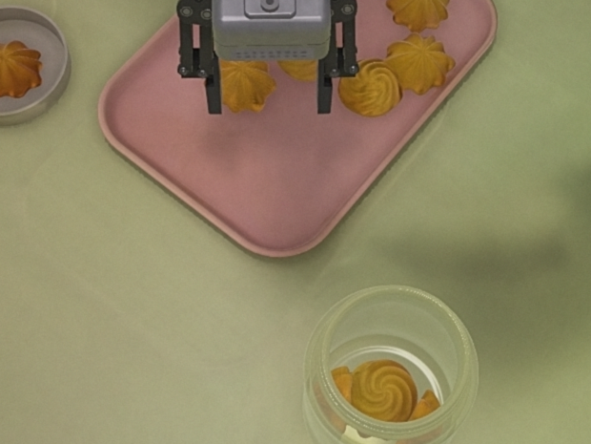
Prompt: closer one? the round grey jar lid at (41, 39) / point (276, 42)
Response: I'd say point (276, 42).

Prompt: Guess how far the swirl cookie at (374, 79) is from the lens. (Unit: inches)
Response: Roughly 26.1 inches.

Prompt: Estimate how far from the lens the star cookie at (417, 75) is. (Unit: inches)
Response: Estimated at 26.3 inches.

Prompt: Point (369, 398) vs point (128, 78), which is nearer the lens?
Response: Closer: point (369, 398)

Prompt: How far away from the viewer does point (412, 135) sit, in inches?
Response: 25.7 inches, roughly.

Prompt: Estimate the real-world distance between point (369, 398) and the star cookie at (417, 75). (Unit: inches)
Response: They're about 8.5 inches apart.

